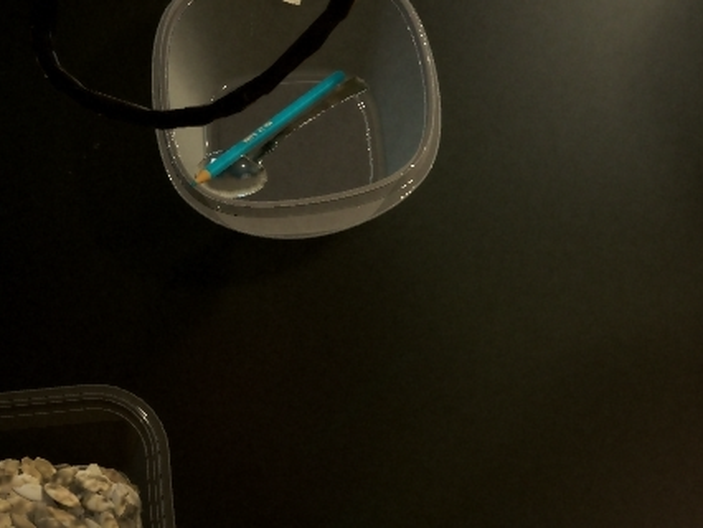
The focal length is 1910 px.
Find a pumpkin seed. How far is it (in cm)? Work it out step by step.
Location: (91, 505)
Edge pixels: (79, 499), (113, 506)
Size in the image = √((113 - 79)² + (506 - 499)²) = 35 px
Actual size ≈ 1.9 cm
Distance = focal length · actual size / size in the image = 1910 · 1.9 / 35 = 103.7 cm
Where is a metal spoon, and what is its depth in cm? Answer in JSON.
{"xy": [233, 185], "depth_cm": 109.0}
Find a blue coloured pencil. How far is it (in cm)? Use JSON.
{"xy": [256, 134], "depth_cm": 108.9}
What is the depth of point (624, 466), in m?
1.095
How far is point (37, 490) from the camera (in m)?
1.035
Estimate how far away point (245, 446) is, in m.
1.089
